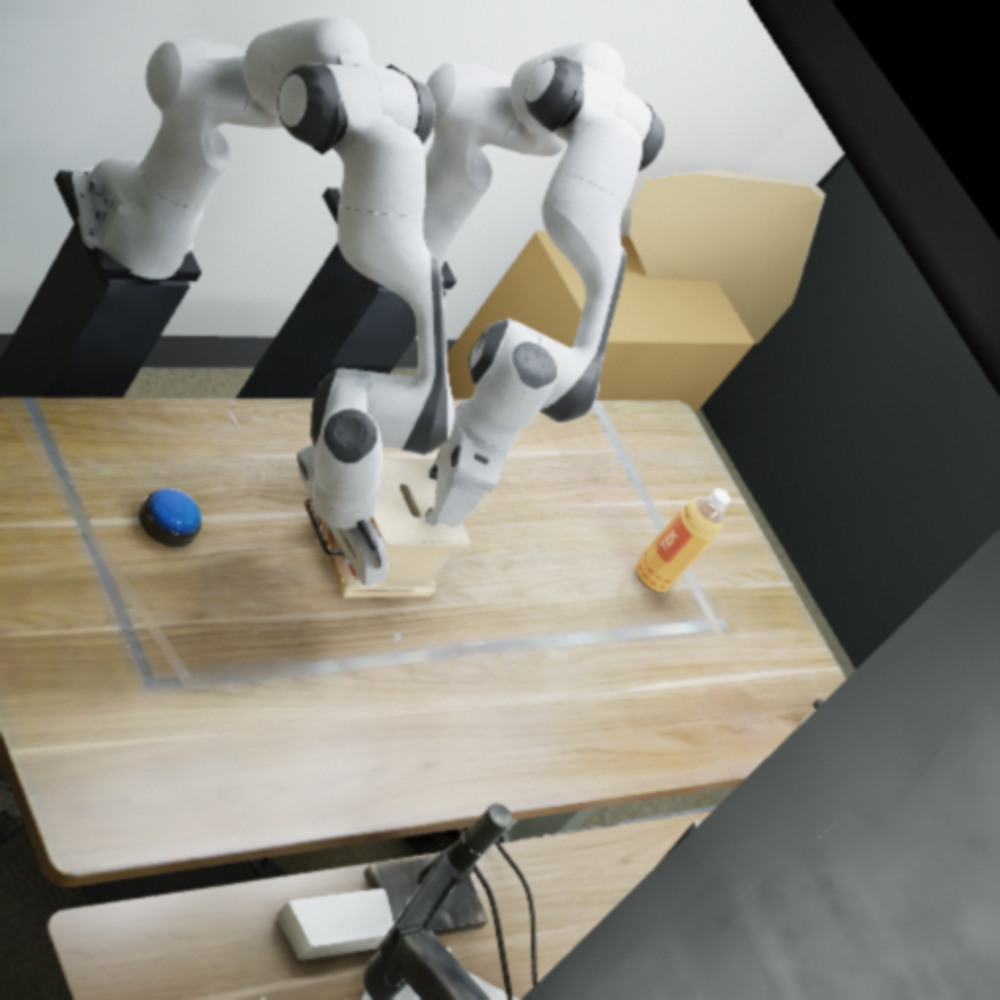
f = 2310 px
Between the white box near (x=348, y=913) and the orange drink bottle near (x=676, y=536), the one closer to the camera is the white box.
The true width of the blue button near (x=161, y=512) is 0.08 m.
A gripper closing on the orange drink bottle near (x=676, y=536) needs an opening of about 0.07 m.
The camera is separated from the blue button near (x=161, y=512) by 3.13 m.
